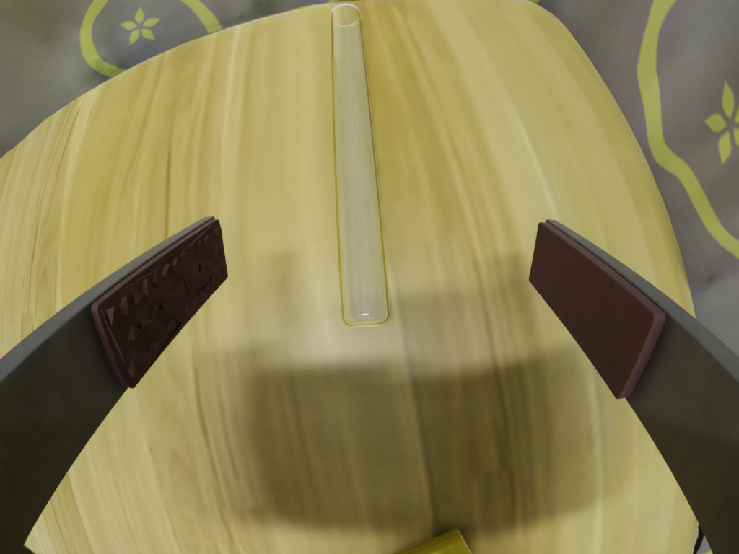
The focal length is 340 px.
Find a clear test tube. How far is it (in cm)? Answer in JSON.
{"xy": [361, 298], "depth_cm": 12.6}
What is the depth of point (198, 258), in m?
0.08
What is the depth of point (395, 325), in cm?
14.3
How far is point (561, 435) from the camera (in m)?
0.13
